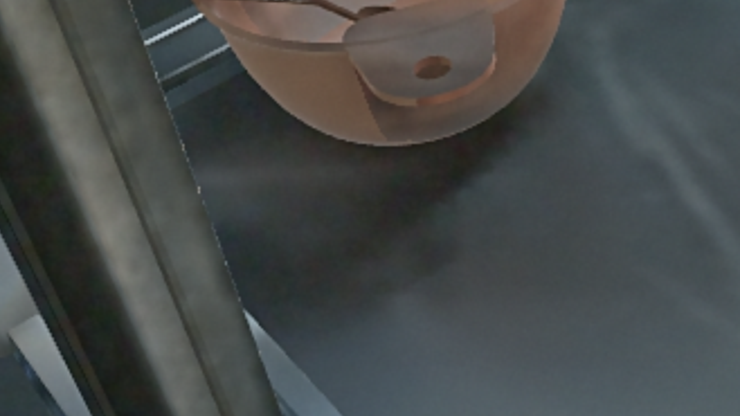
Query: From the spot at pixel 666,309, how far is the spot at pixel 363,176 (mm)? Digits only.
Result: 124
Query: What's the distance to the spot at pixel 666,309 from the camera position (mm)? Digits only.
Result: 401
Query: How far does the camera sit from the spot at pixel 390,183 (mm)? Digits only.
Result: 471
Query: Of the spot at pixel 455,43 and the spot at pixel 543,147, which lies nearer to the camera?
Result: spot at pixel 455,43
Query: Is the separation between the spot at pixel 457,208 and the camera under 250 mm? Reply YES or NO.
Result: NO.
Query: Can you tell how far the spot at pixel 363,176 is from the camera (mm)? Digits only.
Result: 476
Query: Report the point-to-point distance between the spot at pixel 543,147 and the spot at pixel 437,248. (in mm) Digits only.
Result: 58
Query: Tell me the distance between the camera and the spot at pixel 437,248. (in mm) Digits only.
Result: 441
